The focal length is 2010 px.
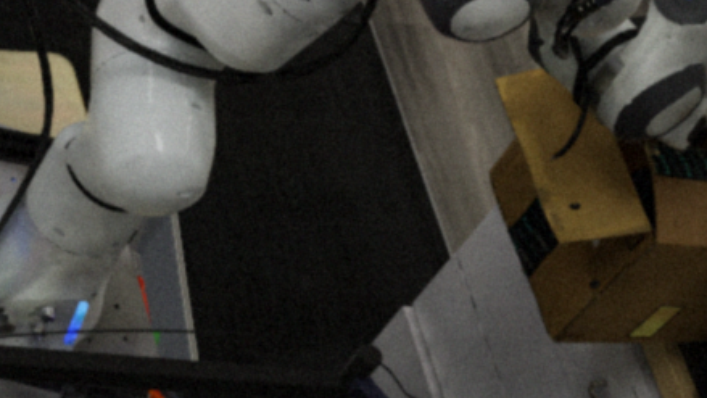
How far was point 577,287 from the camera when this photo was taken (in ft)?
7.31

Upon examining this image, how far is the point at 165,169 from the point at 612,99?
49.7 centimetres

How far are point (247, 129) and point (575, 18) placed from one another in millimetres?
1822

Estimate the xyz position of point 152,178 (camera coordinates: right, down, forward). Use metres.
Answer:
(-0.173, -0.018, 1.730)

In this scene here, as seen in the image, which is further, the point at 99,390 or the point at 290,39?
the point at 99,390

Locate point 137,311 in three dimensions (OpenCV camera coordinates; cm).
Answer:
(-22.9, 12.0, 214.1)

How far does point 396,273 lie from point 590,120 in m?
1.33

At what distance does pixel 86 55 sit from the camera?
3447 mm

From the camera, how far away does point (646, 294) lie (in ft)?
7.26

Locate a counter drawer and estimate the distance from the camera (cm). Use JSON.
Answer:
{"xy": [448, 298], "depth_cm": 281.8}

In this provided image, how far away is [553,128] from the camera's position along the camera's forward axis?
2163mm

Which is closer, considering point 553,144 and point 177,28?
point 177,28

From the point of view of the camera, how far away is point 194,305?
3.24 m

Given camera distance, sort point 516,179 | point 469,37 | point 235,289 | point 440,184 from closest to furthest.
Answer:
point 469,37 → point 516,179 → point 235,289 → point 440,184

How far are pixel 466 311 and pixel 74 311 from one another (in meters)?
0.91

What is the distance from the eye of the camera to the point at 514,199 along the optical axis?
2.34 m

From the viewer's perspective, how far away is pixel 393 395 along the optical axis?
292.1 centimetres

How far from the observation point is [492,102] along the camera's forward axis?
12.570 ft
